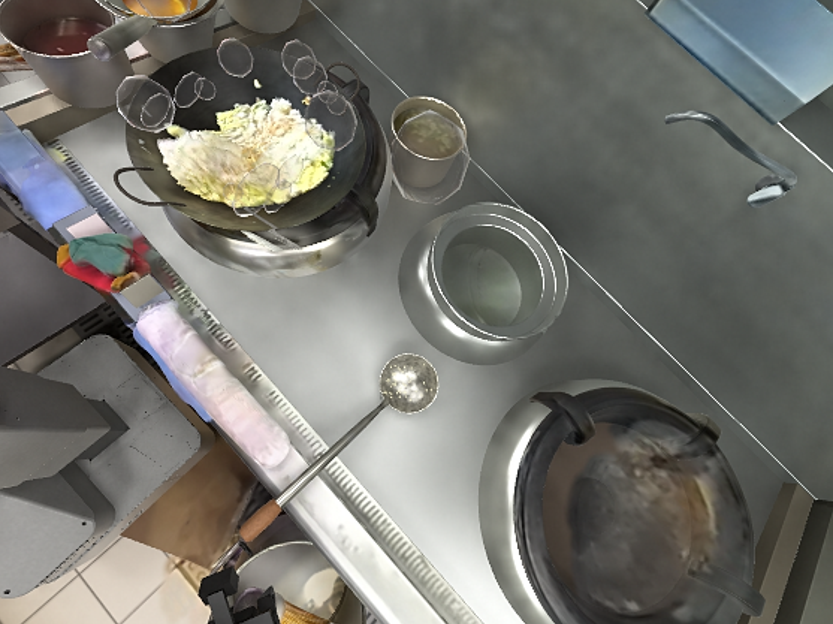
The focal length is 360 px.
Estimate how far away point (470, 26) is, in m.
0.79
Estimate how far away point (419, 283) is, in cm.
82.5
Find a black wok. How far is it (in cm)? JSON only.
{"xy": [169, 195], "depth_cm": 67.5}
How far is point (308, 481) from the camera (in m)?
0.66
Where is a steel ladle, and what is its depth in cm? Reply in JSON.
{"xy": [406, 377], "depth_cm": 81.9}
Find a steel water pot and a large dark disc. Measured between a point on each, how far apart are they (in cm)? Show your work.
Steel water pot: at (453, 294), depth ≈ 91.2 cm
Large dark disc: at (619, 521), depth ≈ 84.3 cm
Gap in the image plane ≈ 64.5 cm
Depth gap = 91.2 − 84.3 = 6.9 cm
Distance = √(gap in the image plane² + depth gap²) = √(64.5² + 6.9²) = 64.9 cm
